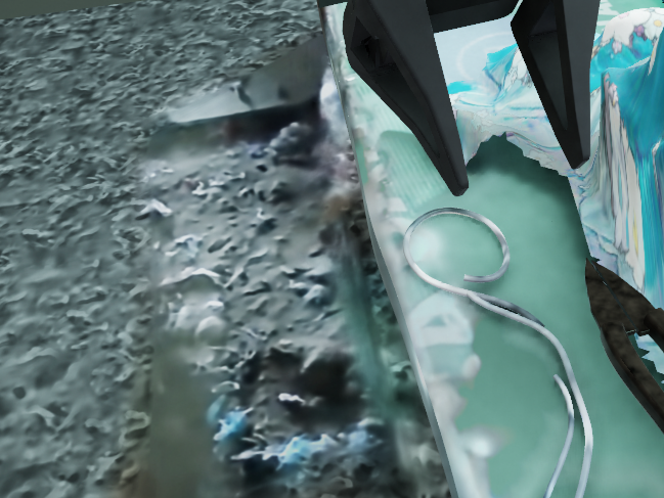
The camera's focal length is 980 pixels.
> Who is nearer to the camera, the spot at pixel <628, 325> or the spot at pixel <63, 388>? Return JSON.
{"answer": "spot at pixel <628, 325>"}
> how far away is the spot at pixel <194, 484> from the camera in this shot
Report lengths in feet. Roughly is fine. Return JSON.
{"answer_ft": 5}
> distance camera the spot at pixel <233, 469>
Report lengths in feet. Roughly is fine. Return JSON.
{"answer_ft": 5}
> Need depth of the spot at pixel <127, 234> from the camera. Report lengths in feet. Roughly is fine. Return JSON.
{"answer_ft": 6}
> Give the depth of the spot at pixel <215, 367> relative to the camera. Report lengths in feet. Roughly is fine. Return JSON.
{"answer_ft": 5}
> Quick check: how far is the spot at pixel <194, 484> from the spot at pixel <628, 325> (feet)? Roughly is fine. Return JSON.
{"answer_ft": 4}
